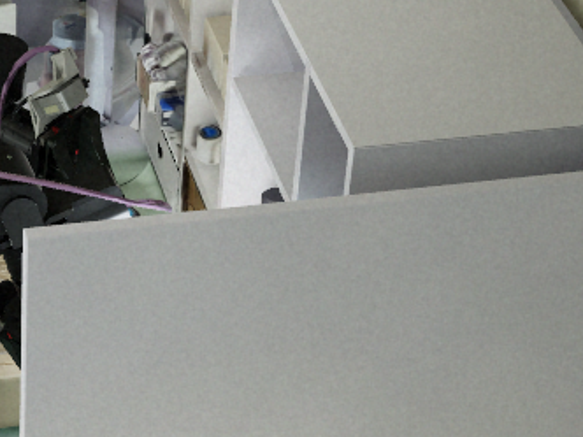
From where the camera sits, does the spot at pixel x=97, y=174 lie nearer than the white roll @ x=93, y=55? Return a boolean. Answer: true
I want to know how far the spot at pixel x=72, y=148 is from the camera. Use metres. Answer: 2.49 meters
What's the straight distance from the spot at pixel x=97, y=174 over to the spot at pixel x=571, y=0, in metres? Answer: 0.48 meters
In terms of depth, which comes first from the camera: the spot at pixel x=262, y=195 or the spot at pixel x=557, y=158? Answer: the spot at pixel x=557, y=158
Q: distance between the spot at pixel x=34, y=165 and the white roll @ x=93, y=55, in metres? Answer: 0.42 meters
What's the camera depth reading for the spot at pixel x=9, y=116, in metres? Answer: 2.48 meters
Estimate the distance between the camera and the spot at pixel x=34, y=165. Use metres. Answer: 2.46 meters
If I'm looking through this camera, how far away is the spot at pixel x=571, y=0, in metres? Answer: 2.09 meters
